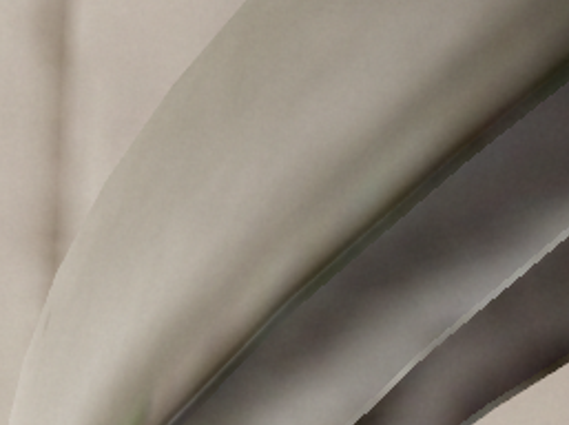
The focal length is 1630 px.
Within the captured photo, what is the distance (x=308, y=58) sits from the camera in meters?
0.08

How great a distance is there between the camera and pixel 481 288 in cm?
6.4

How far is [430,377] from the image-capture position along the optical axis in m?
0.08

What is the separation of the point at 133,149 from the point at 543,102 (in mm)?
37

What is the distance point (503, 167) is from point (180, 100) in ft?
0.10

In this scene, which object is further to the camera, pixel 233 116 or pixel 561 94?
pixel 233 116

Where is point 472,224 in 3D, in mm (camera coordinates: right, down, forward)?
(7, 0, 62)

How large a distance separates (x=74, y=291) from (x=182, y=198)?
0.01 meters

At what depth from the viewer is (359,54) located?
0.07 metres

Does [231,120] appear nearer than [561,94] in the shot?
No

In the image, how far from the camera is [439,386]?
0.258ft

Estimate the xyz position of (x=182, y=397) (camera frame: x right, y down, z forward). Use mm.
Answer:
(-4, 8, 67)

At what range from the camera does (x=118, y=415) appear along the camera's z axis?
7.3 centimetres

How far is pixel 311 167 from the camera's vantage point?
6.9cm

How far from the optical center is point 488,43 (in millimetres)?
64

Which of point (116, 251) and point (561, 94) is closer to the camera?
point (561, 94)
